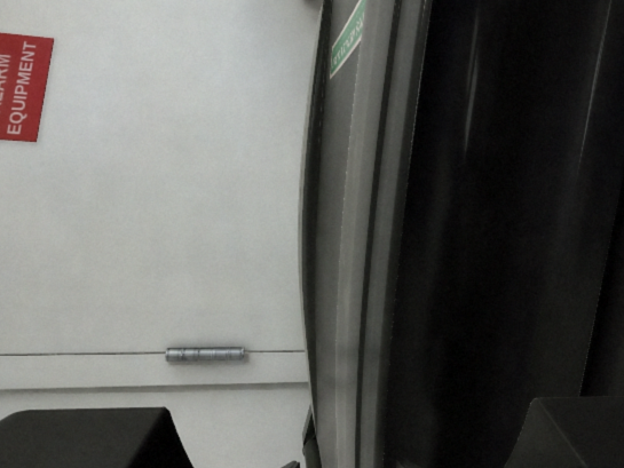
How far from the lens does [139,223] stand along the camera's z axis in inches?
28.79

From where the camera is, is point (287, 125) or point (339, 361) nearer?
point (339, 361)

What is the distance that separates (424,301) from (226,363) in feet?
1.960

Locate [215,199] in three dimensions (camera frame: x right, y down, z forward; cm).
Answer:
(-17.2, -6.1, 75.5)

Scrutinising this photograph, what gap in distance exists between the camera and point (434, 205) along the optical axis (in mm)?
147

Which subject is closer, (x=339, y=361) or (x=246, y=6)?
(x=339, y=361)

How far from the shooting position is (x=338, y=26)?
1.215 ft

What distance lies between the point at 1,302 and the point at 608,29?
82.6 cm

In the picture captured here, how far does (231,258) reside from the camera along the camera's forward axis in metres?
0.732

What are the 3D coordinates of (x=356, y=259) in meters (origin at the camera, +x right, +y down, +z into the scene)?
(0.019, 0.010, 0.163)

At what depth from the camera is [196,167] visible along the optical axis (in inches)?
30.14

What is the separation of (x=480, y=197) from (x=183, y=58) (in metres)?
0.809

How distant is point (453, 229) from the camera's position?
0.147 m

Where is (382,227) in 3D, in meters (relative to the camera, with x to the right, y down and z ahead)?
(0.024, -0.002, 0.133)

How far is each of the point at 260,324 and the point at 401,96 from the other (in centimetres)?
63.1

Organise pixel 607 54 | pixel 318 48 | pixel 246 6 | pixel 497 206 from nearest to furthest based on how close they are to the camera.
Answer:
pixel 607 54
pixel 497 206
pixel 318 48
pixel 246 6

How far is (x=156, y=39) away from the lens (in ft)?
2.687

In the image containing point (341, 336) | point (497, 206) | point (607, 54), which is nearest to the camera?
point (607, 54)

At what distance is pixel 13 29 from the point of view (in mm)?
794

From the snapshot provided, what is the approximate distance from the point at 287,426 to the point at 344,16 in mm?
616

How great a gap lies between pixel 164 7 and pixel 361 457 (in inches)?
36.15

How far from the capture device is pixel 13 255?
699 millimetres

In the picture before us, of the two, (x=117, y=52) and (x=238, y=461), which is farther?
(x=117, y=52)
